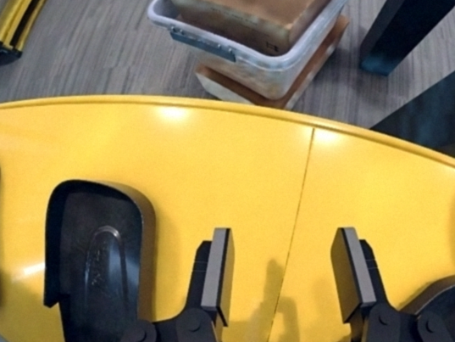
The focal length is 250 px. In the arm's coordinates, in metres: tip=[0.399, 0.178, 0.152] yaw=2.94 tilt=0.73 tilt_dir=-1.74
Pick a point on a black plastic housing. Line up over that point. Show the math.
Black plastic housing: at (79, 247)
Spot straight below the gripper: (278, 218)
Error right in the picture ≈ -0.239 m
Error up in the picture ≈ -0.036 m
Picture right, in the arm's axes = (cos(yaw), sin(yaw)) = (cos(2.94), sin(2.94)) = (-0.980, 0.200)
Picture up, in the arm's axes = (-sin(yaw), cos(yaw)) = (-0.200, -0.980)
Move = error right × picture right + error up × picture up = -0.239 × (-0.980, 0.200) + (-0.036) × (-0.200, -0.980) = (0.241, -0.013) m
Goal = tip + move = (0.399, 0.178) + (0.241, -0.013) = (0.640, 0.165) m
Length of the move = √(0.241² + (-0.013)²) = 0.241 m
Already lined up (within 0.02 m)? 0.241 ≥ 0.02, so no
